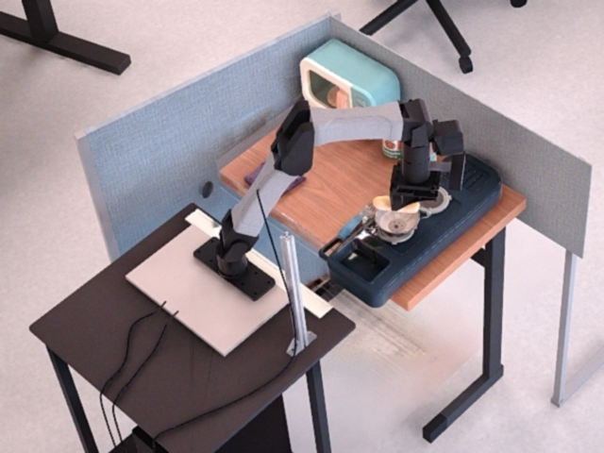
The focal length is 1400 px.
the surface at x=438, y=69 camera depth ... 4.5 metres
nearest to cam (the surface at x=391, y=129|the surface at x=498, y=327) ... the surface at x=391, y=129
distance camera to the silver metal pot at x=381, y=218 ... 3.1 metres
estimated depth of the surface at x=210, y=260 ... 3.1 metres
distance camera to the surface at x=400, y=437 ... 3.6 metres
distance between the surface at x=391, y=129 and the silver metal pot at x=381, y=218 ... 0.3 metres
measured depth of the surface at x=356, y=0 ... 4.8 metres
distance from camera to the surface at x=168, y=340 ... 3.0 metres
